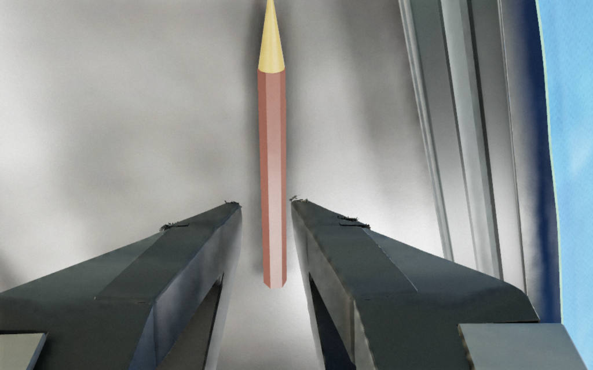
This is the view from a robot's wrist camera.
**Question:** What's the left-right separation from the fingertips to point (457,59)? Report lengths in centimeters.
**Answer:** right: 4.6 centimetres

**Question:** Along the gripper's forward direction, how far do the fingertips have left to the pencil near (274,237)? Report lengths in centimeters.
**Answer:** about 2.0 centimetres

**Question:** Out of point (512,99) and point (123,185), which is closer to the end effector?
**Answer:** point (123,185)

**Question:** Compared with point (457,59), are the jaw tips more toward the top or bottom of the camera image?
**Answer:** bottom

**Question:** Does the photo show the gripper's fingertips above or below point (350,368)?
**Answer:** above

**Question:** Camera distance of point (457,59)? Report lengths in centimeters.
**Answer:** about 15.6 centimetres

